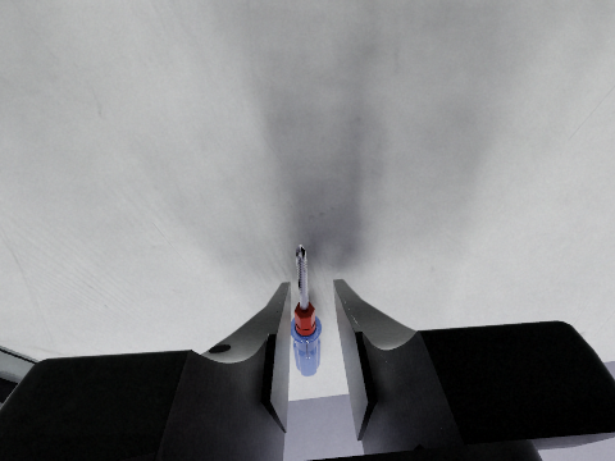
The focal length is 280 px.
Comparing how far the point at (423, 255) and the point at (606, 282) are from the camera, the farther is the point at (606, 282).
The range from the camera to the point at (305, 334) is 7.1 inches.
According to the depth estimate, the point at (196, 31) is 3.1 inches from the camera.
